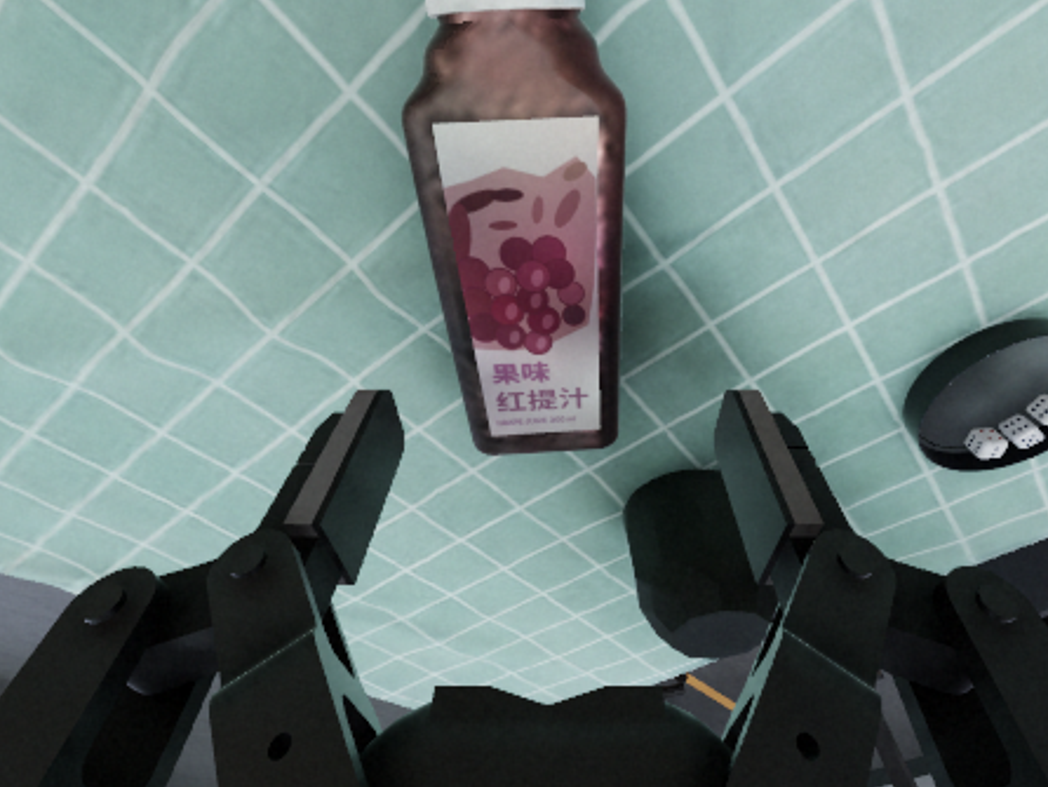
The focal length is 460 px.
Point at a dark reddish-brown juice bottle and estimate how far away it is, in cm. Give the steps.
Position in the image: (525, 301)
Endpoints: (514, 9), (514, 452)
Size in the image = 452 − 9 = 443 px
True size ≈ 14.1 cm
Depth = focal length × true size / size in the image = 460 × 14.1 / 443 = 14.6 cm
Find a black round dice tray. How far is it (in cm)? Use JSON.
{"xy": [938, 426], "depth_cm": 22.9}
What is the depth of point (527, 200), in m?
0.128
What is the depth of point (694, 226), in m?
0.174
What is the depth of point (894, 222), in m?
0.177
